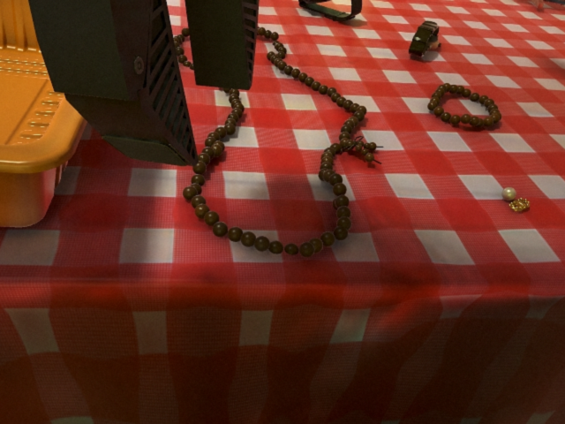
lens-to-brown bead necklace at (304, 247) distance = 23.0 cm
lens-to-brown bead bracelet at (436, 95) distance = 37.7 cm
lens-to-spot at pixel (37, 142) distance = 16.8 cm
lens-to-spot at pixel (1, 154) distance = 15.9 cm
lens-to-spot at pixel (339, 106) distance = 36.0 cm
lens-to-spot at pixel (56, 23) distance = 11.7 cm
